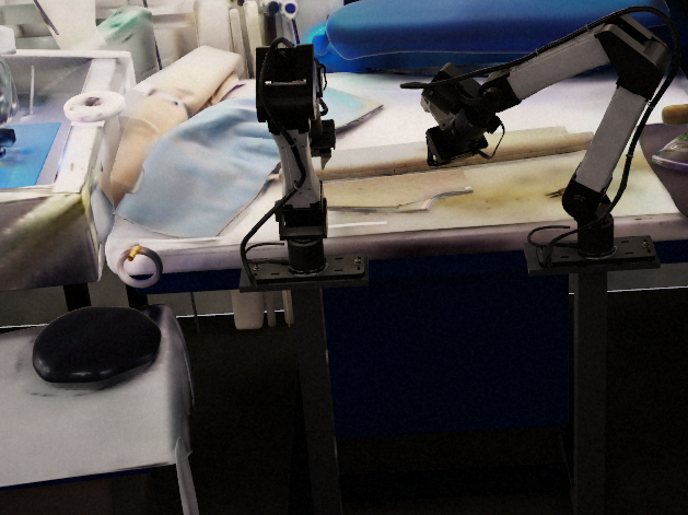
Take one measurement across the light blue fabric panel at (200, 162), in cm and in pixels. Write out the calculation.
Physical span ~ 23.6 cm
Edges: (160, 135), (254, 199)
Span in the image = sqrt((254 - 160)**2 + (199 - 135)**2) = 114 px
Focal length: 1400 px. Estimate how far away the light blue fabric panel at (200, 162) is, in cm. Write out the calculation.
Depth = focal length * physical span / span in the image = 1400 * 23.6 / 114 = 289.8 cm
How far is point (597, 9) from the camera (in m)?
3.048
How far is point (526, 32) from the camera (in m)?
3.067
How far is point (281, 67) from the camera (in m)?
2.236
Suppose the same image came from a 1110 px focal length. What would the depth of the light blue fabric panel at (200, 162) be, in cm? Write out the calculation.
Depth = focal length * physical span / span in the image = 1110 * 23.6 / 114 = 229.8 cm
